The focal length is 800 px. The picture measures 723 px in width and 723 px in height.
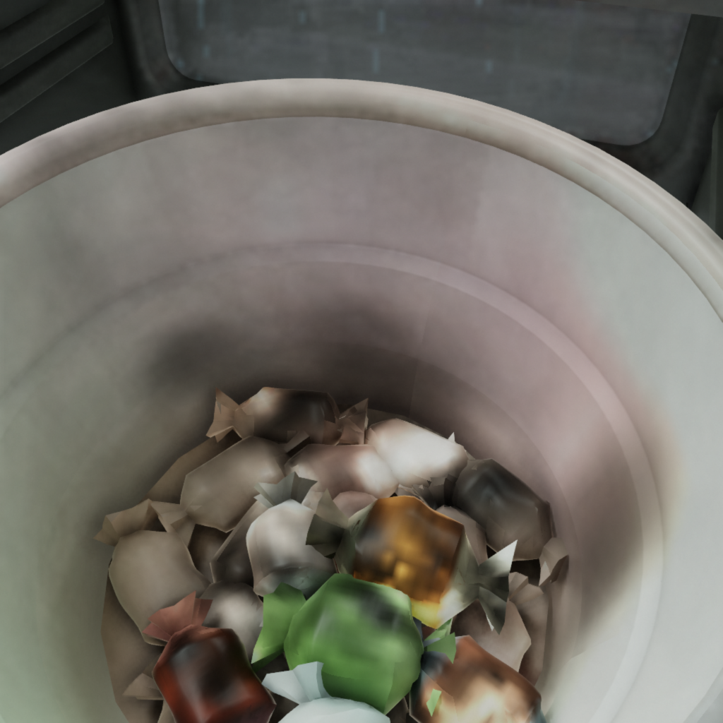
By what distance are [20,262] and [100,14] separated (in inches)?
13.77

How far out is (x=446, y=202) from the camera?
0.090 meters

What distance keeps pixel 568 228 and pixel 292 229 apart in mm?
32

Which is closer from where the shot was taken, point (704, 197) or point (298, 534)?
point (298, 534)

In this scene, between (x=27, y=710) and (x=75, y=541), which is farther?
(x=75, y=541)

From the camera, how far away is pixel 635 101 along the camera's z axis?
34.8cm

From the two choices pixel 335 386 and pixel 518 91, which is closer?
pixel 335 386

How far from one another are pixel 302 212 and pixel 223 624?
47 mm

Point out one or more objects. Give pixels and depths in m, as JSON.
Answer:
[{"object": "brown sweet", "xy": [439, 548], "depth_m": 0.081}, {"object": "green sweet", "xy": [346, 611], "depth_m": 0.077}]

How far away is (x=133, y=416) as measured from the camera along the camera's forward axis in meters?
0.100

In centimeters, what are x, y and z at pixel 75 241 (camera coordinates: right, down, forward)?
(-3.0, -1.3, 8.3)

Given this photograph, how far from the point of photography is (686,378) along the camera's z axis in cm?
7.3

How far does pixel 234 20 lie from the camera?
383mm

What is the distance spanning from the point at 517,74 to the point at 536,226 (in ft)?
0.980

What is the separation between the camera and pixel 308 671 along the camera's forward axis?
0.245 ft

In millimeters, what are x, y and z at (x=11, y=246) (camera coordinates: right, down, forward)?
(-34, -11, 78)

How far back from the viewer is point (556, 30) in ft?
1.113

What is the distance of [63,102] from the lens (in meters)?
0.368
